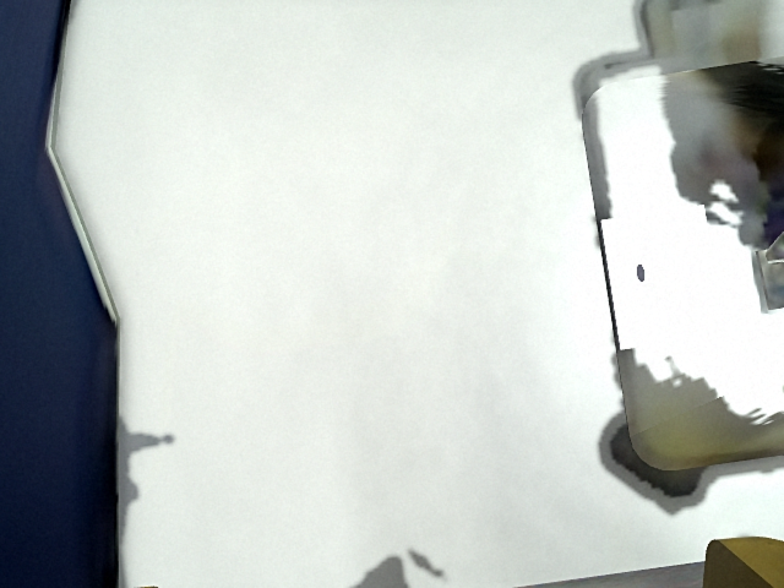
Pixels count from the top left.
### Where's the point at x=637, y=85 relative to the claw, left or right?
Right.

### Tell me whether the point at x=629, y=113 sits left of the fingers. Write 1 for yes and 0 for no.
0

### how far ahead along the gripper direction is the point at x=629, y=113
About 30.5 centimeters.

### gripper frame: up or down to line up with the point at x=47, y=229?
Down.

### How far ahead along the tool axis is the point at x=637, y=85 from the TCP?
About 31.0 centimeters.

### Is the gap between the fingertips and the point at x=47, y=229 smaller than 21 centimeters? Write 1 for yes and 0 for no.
0

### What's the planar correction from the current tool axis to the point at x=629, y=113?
11.0 centimeters right, 1.7 centimeters down.

